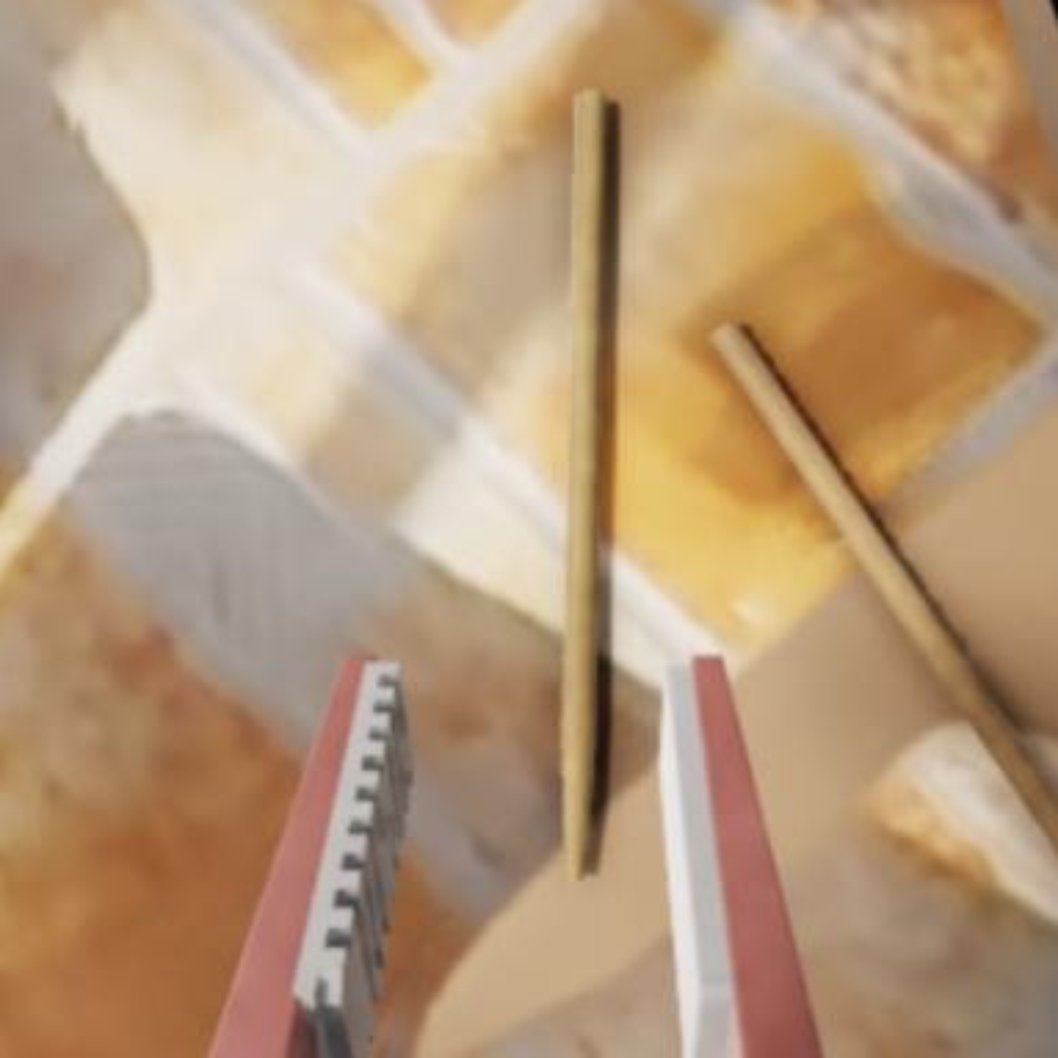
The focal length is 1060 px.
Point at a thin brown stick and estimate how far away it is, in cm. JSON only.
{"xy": [575, 531], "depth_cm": 22.4}
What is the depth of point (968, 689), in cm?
22.1
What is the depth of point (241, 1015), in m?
0.091
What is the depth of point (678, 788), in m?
0.112
